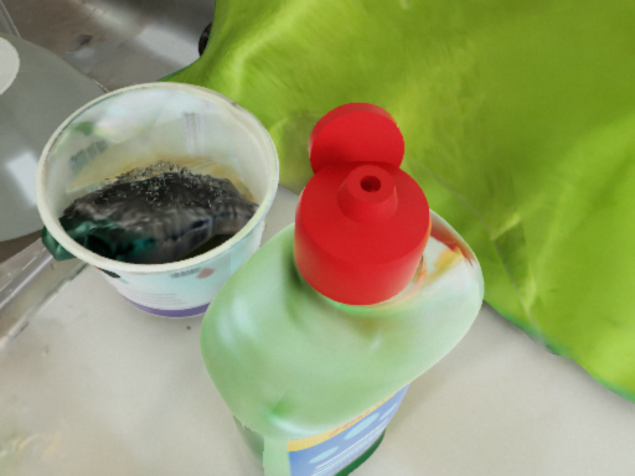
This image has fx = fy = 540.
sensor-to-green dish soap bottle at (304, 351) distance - 12.0cm.
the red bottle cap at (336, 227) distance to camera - 10.4cm.
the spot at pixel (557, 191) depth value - 27.7cm.
